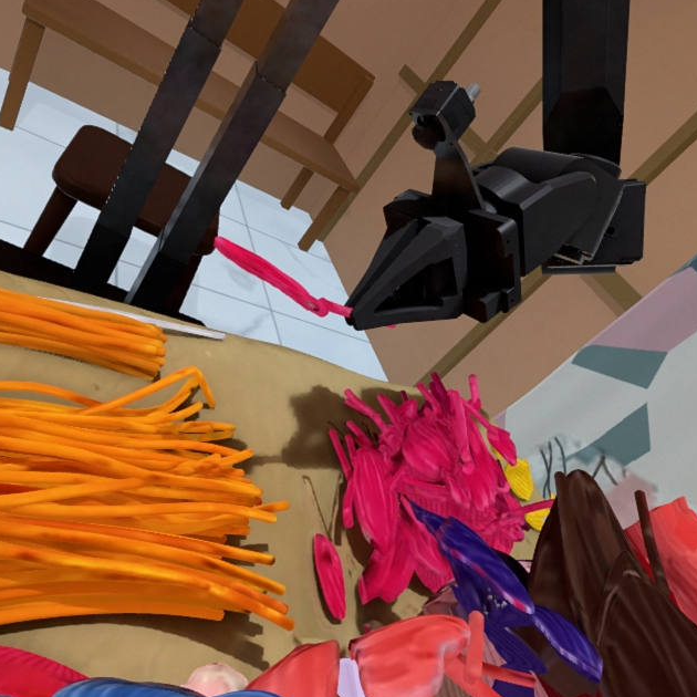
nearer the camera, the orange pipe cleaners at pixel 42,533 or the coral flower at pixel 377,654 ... coral flower
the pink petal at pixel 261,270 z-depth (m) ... 0.265
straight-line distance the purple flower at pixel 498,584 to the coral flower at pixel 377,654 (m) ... 0.113
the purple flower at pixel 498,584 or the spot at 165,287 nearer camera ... purple flower at pixel 498,584
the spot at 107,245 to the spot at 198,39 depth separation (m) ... 0.157
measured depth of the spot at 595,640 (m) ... 0.245
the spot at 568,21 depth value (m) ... 0.531
